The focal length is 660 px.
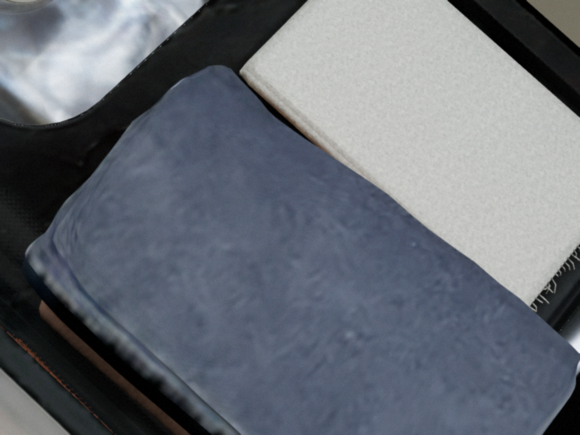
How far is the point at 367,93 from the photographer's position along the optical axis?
2.067 feet

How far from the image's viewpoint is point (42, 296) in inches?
18.77

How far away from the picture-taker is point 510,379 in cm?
46.9

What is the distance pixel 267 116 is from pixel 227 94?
0.034 m

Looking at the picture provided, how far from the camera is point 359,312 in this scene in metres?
0.467

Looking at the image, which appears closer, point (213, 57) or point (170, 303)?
point (170, 303)

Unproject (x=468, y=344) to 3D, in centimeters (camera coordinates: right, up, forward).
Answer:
(12.6, -9.0, 46.9)

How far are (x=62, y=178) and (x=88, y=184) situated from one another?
0.153 meters

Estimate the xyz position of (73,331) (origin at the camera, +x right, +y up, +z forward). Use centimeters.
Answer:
(-15.7, -8.2, 47.9)

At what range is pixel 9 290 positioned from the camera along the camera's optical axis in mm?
577

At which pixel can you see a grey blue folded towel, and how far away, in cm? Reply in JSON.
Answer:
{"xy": [348, 286], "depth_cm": 46.8}

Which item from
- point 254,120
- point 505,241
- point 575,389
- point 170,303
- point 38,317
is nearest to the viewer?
point 170,303

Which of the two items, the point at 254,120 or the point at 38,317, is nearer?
the point at 254,120

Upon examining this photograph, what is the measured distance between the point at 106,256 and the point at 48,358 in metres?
0.117

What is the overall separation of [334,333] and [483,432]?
0.125 m

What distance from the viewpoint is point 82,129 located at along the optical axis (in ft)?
2.008

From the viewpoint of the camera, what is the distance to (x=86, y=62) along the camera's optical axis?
0.790m

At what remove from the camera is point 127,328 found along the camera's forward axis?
0.456m
